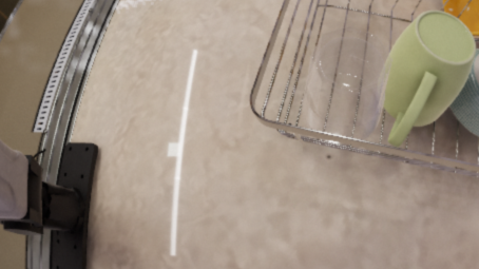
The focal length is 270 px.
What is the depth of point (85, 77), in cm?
39.3
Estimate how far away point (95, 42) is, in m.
0.42
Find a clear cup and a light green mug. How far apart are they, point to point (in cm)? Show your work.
Clear cup: pixel (345, 72), depth ≈ 19.5 cm
Light green mug: pixel (424, 50), depth ≈ 18.2 cm
Offset in the image plane ≈ 6.4 cm
Depth offset = 19.5 - 18.2 = 1.3 cm
Straight-line distance = sqrt(offset in the image plane^2 + depth offset^2) = sqrt(6.4^2 + 1.3^2) = 6.5 cm
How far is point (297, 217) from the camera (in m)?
0.27
